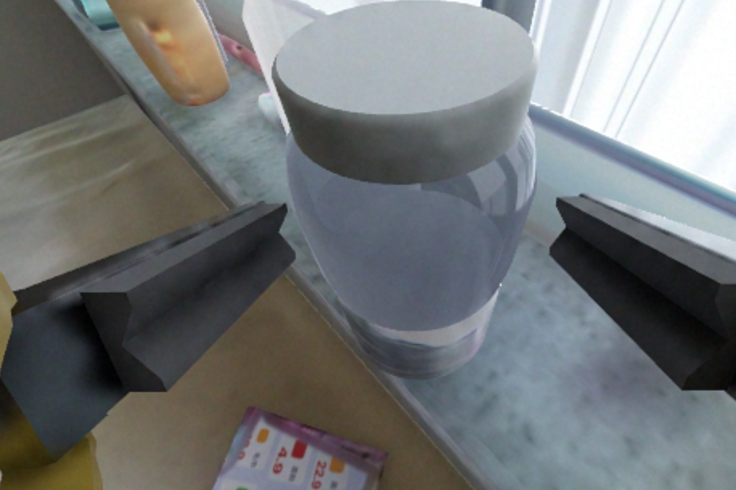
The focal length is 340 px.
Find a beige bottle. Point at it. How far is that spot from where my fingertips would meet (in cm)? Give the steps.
Where the fingertips would meet: pixel (420, 215), depth ≈ 13.2 cm
Beige bottle: pixel (185, 63), depth ≈ 27.7 cm
Forward = object depth - fingertip depth = 27.7 - 13.2 = 14.5 cm
Right of the fingertips ≈ -19.0 cm
Down from the fingertips ≈ -15.0 cm
Distance = sqrt(forward^2 + right^2 + down^2) = sqrt(14.5^2 + (-19.0)^2 + (-15.0)^2) = 28.2 cm
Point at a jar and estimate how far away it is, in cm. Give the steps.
Location: (421, 294)
Opposite edges: (313, 257), (517, 246)
Apparent size = sqrt((517 - 313)^2 + (257 - 246)^2) = 204 px
Real size ≈ 5.7 cm
Distance = focal length * real size / apparent size = 340 * 5.7 / 204 = 9.5 cm
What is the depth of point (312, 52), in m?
0.073
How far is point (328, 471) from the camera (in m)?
0.281
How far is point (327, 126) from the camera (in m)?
0.062
